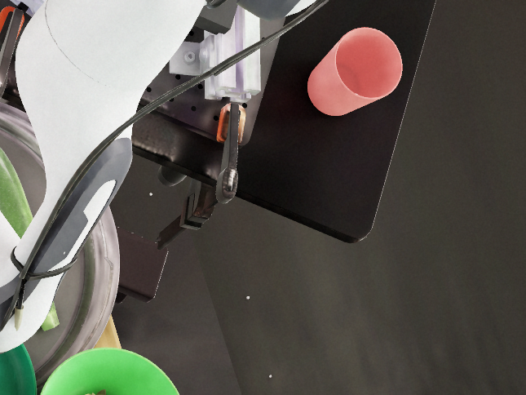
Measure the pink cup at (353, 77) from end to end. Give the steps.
Real size: about 10.8 cm
Edge pixels: (320, 111), (391, 40)
Size in the image = sqrt((391 - 320)^2 + (111 - 40)^2) = 100 px
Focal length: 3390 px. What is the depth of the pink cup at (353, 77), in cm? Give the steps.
Depth = focal length * real size / size in the image = 3390 * 10.8 / 100 = 366.1 cm
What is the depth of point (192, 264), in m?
4.268
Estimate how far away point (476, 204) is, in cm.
442.6
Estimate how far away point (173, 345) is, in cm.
423.6
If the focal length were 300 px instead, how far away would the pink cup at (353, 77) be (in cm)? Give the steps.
Depth = focal length * real size / size in the image = 300 * 10.8 / 100 = 32.4 cm
